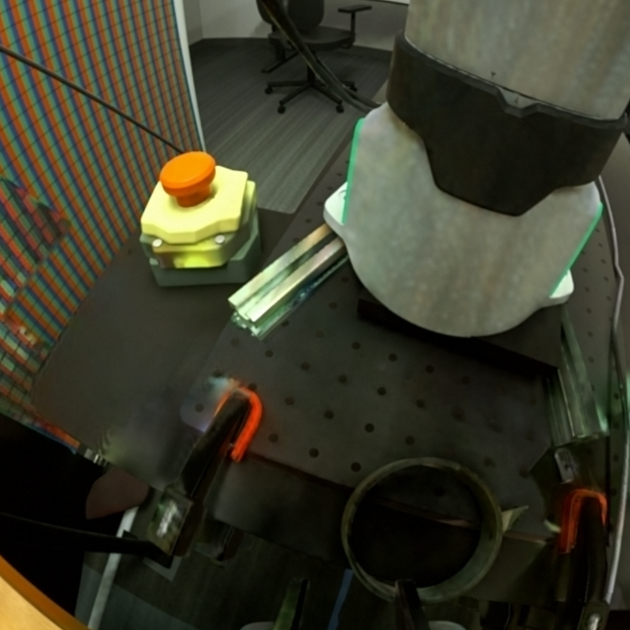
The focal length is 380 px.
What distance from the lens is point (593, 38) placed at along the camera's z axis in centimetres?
7.8

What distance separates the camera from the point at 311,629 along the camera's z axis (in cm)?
74.9

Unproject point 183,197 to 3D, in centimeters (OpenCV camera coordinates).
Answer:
(-9.4, -8.3, 25.2)

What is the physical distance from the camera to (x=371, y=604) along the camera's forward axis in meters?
0.783

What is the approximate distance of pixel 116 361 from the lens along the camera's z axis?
258 mm

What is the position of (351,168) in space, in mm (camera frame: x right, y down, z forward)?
(21, -87, 215)

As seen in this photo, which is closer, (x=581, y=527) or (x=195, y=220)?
(x=581, y=527)

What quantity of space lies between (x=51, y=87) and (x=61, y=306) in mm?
488

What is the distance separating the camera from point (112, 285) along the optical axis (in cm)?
29.9

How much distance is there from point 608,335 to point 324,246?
9.65 inches

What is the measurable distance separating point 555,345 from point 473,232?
10.6 cm

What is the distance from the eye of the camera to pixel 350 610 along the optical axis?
2.548ft

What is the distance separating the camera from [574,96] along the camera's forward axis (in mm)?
98

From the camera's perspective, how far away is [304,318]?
26.2 cm

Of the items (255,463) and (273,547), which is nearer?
(255,463)

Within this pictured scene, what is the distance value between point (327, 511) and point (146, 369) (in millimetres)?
157

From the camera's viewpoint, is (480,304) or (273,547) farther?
(273,547)
